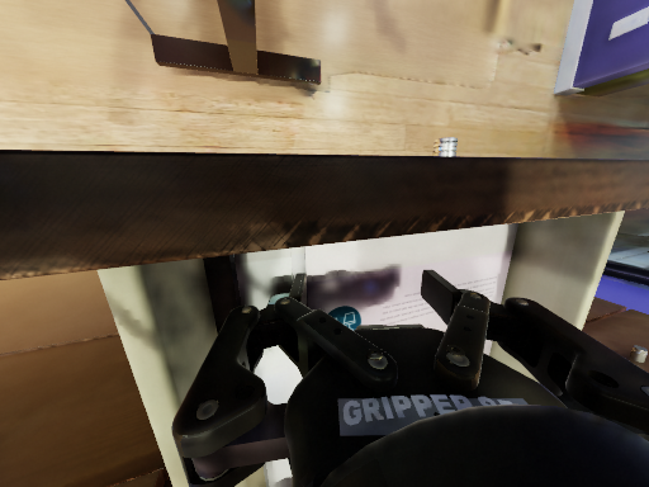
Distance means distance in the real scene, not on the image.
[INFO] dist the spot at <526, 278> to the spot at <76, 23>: 1425 mm
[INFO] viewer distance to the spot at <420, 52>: 1099 mm
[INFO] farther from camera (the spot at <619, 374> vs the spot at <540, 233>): The spot at <540, 233>
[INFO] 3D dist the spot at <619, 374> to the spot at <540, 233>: 169 mm
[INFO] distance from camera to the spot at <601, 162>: 60 mm
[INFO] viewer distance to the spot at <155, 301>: 75 mm
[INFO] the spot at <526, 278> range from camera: 201 mm
